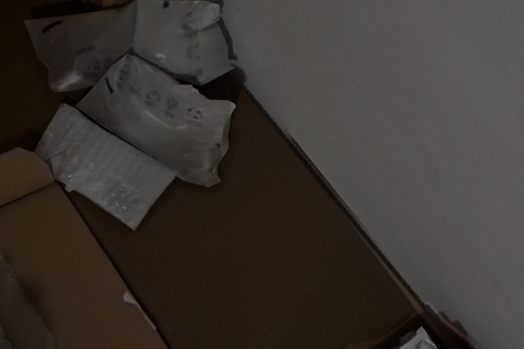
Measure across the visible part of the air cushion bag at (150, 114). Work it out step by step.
True size ~ 15.3 cm
Opposite edges: (93, 87), (226, 150)
Size in pixels = sqrt((226 - 93)**2 + (150 - 87)**2) = 147 px
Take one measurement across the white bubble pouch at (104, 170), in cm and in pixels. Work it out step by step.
True size ~ 13.9 cm
Opposite edges: (44, 132), (154, 202)
Size in pixels = sqrt((154 - 44)**2 + (202 - 132)**2) = 130 px
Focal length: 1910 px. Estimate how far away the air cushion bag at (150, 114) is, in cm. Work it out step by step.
Distance = focal length * true size / size in pixels = 1910 * 15.3 / 147 = 198.8 cm
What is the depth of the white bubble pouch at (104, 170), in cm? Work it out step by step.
Distance = focal length * true size / size in pixels = 1910 * 13.9 / 130 = 204.2 cm
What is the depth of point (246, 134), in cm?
198.1
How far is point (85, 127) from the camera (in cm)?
195.0
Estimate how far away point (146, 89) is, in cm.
191.0
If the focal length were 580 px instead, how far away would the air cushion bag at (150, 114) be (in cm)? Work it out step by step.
Distance = focal length * true size / size in pixels = 580 * 15.3 / 147 = 60.4 cm
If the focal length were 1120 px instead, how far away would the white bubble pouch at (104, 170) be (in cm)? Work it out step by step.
Distance = focal length * true size / size in pixels = 1120 * 13.9 / 130 = 119.8 cm
